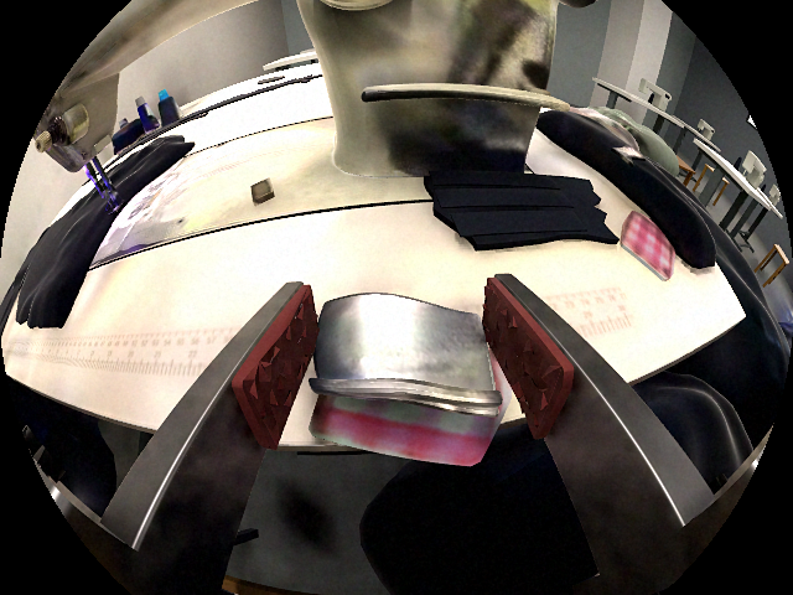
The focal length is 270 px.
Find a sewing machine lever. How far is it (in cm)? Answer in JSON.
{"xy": [379, 94], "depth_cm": 9.6}
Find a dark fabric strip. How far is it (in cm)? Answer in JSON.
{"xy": [516, 222], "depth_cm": 12.6}
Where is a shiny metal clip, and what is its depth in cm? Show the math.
Location: (377, 363)
Edge pixels: (317, 338), (490, 362)
Span in the image = sqrt((490 - 317)^2 + (362 - 338)^2) = 175 px
True span: about 4.6 cm
Distance from the camera = focal length * true span / span in the image = 270 * 4.6 / 175 = 7.1 cm
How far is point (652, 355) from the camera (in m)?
0.088
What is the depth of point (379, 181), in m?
0.161
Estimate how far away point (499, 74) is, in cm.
10.9
